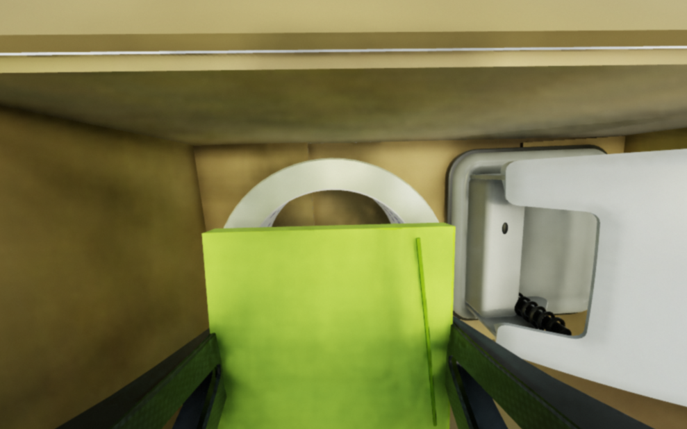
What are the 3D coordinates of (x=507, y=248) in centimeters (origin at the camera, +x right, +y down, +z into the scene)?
(8.2, 1.7, 13.2)

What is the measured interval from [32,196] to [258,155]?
91 millimetres

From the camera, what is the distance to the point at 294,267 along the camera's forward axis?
0.080 meters

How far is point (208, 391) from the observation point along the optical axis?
0.254 ft

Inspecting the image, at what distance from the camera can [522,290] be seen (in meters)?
0.160

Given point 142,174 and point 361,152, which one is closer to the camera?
point 142,174

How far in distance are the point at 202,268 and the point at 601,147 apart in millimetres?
240

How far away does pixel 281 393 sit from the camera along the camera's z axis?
0.275 ft

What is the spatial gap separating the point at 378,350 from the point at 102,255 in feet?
0.306

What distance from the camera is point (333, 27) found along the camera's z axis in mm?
41

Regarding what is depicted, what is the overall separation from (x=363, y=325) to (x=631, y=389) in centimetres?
10.9

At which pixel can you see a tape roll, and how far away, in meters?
[263,209], 0.107 meters

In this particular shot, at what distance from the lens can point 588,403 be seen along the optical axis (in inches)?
1.95

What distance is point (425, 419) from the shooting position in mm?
87

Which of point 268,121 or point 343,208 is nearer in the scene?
point 268,121

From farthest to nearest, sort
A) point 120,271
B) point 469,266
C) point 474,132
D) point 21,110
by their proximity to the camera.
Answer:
point 469,266 → point 474,132 → point 120,271 → point 21,110

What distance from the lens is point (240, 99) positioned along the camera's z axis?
0.060 meters

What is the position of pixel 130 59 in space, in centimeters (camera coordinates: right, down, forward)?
(-3.5, -2.5, 4.2)
